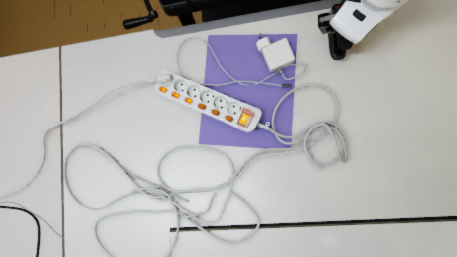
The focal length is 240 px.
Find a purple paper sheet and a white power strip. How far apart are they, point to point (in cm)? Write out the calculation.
Purple paper sheet: pixel (245, 51), depth ≈ 70.0 cm
White power strip: pixel (241, 114), depth ≈ 64.3 cm
Offset across the image ≈ 19.0 cm
Depth offset = 70.0 − 64.3 = 5.7 cm
Distance = √(offset across the image² + depth offset²) = √(19.0² + 5.7²) = 19.8 cm
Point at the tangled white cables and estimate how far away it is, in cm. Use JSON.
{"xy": [313, 126], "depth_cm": 61.5}
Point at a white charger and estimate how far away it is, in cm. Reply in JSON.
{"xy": [275, 55], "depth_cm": 65.4}
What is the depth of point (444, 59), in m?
0.610
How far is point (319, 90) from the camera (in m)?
0.654
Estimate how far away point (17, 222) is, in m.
0.774
